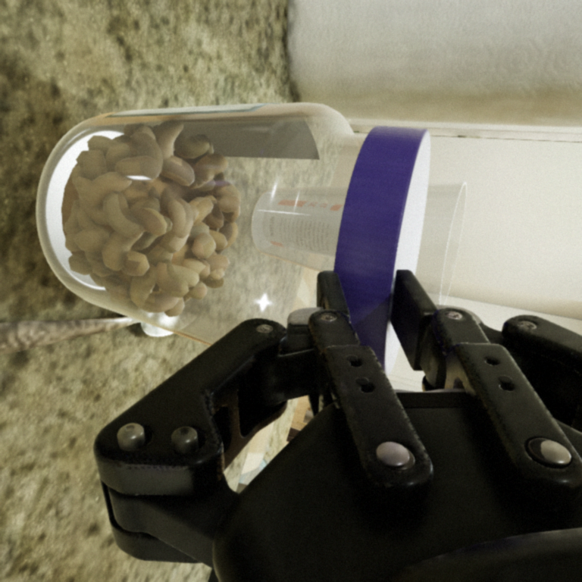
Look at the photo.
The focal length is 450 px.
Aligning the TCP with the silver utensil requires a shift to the left.
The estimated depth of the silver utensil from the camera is 23.6 cm.
